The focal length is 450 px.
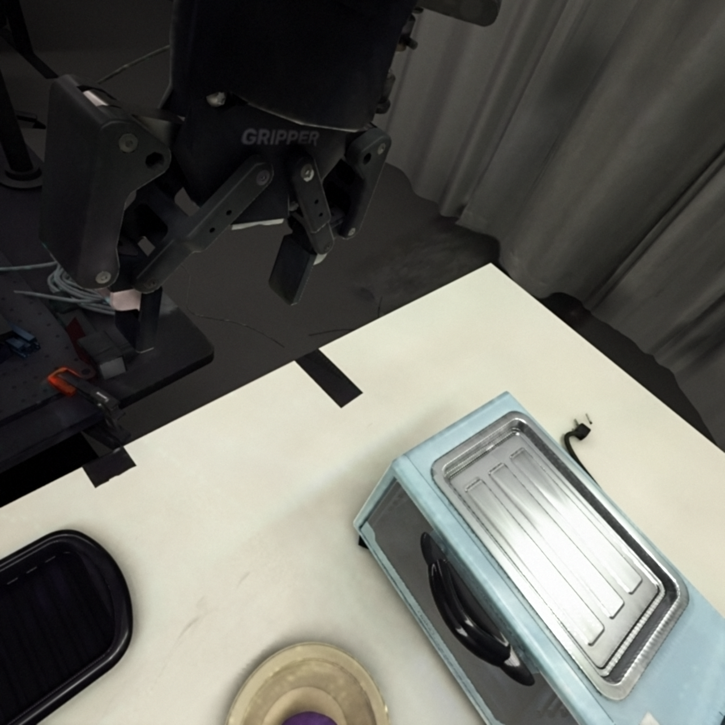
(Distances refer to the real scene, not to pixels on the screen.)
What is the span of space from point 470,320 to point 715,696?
0.644 m

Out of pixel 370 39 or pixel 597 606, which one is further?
pixel 597 606

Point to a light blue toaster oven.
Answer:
(548, 692)

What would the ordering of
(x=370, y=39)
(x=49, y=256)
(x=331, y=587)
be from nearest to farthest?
1. (x=370, y=39)
2. (x=331, y=587)
3. (x=49, y=256)

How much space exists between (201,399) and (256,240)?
89.3 cm

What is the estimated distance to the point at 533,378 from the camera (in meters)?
0.843

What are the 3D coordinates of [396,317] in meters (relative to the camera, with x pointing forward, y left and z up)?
(0.855, -0.065, 0.085)

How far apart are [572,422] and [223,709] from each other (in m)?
0.660

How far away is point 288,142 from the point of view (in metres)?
0.175

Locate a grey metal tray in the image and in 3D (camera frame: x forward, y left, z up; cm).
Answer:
(607,625), at (39.1, -21.2, -22.7)

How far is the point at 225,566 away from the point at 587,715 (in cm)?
37.8

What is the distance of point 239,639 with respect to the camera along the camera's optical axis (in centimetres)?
48.5

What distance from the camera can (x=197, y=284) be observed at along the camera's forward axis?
6.017ft

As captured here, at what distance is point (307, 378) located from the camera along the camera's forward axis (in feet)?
2.357

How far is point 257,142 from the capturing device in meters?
0.164

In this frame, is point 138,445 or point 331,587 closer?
point 331,587

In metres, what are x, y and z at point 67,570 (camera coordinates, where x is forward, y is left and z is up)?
(0.484, 0.315, -0.222)

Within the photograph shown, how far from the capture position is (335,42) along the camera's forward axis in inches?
5.13

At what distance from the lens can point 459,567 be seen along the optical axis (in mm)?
402
